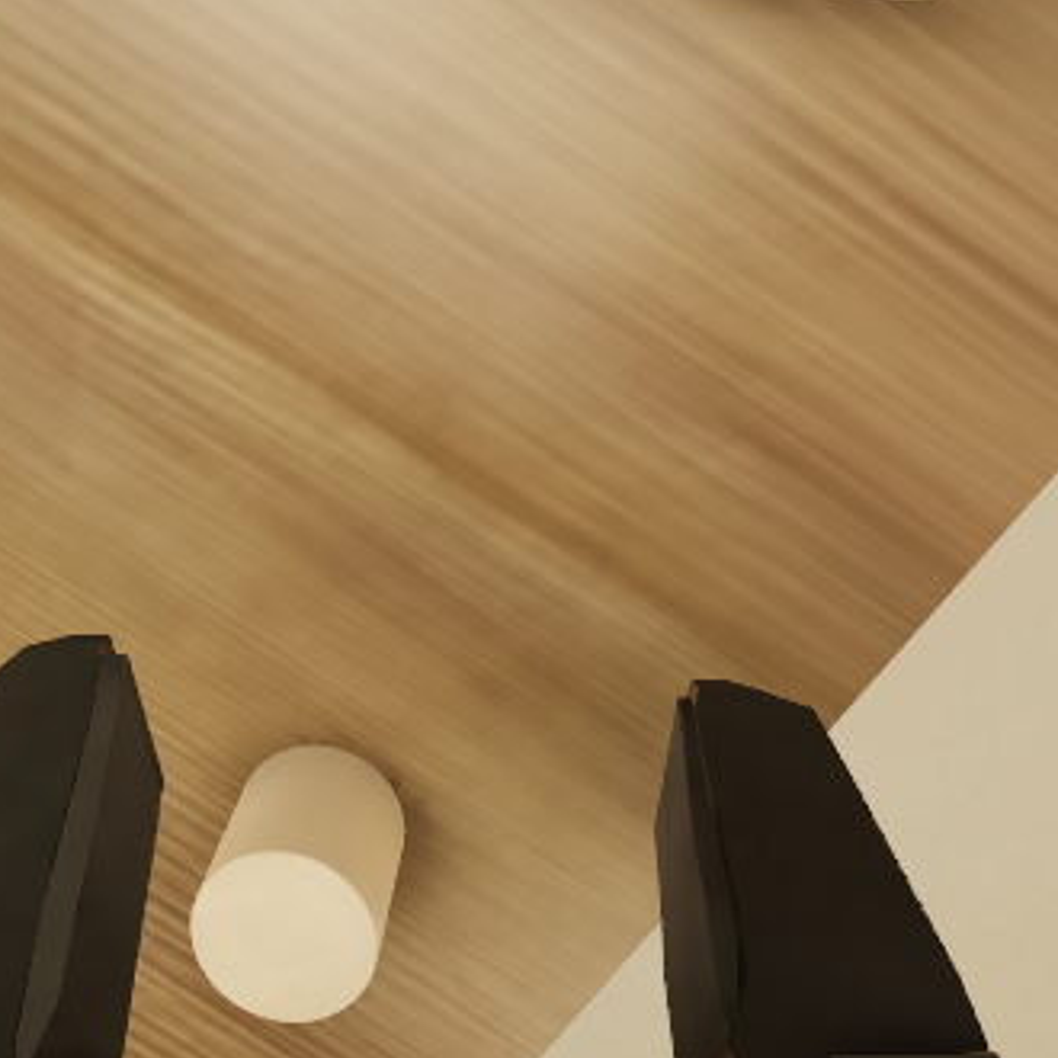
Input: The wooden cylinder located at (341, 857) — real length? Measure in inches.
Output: I'd put the wooden cylinder located at (341, 857) at 1.6 inches.
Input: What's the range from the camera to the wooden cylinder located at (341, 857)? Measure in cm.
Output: That's 20.0 centimeters.
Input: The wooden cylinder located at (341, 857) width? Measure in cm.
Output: About 2.7 centimeters, judging by the image.
